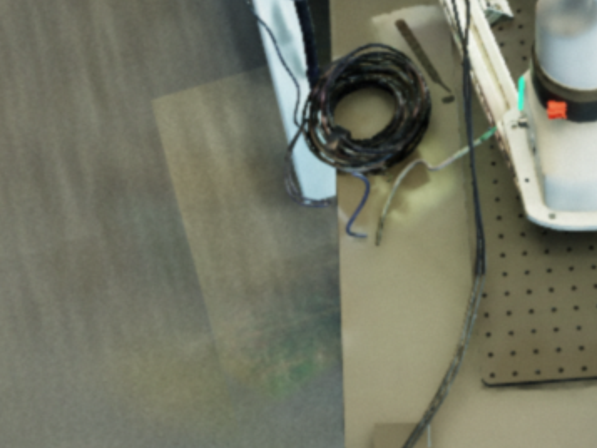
Input: From the camera's point of view, is the black cable coil at pixel (375, 154) or the surface at (104, 99) farther away?
Output: the surface at (104, 99)
Input: Which has the larger distance to the camera, the surface at (14, 139) or the surface at (330, 106)?
Output: the surface at (14, 139)
Input: Distance of the surface at (502, 149) from camera < 0.84 metres?
Output: no
